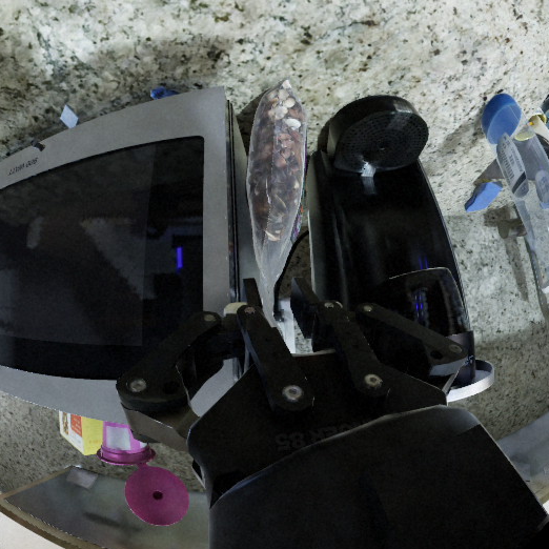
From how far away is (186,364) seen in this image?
0.098m

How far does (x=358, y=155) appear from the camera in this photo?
0.318 metres

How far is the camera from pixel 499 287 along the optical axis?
22.55 inches

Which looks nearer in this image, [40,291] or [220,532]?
[220,532]

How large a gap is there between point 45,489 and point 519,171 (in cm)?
94.4

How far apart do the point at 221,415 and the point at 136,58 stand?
0.274 meters

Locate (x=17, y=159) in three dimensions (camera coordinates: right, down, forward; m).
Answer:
(-0.285, -0.126, 0.206)

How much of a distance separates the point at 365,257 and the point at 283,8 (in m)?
0.272

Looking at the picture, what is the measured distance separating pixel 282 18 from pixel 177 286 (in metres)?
0.226

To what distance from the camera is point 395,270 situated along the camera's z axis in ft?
1.084

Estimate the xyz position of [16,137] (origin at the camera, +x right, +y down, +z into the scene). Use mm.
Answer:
(-313, -166, 216)

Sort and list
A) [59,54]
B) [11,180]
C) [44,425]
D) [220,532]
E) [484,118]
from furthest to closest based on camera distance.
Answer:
[44,425] → [484,118] → [11,180] → [59,54] → [220,532]

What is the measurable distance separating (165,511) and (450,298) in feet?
0.943

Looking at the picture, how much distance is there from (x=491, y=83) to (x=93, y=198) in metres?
0.444

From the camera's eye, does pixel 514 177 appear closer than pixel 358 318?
No

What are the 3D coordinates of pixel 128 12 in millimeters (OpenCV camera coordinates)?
(-105, -203, 131)

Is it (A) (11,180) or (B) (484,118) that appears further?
(B) (484,118)

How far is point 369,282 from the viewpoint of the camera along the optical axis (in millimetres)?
321

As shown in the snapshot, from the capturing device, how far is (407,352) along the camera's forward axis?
11.4cm

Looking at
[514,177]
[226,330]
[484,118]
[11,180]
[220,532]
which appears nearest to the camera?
[220,532]

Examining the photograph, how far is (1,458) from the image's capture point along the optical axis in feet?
1.522

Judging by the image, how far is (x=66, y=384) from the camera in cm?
15.0

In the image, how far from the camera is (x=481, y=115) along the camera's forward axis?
0.905 ft
